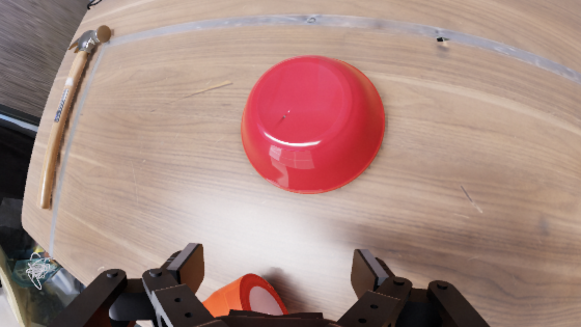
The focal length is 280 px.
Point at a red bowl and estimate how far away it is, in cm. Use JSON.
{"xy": [299, 100], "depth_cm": 24.7}
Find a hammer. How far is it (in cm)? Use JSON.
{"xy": [84, 53], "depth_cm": 43.1}
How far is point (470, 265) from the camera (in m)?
0.236
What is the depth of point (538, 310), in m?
0.201
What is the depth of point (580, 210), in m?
0.197
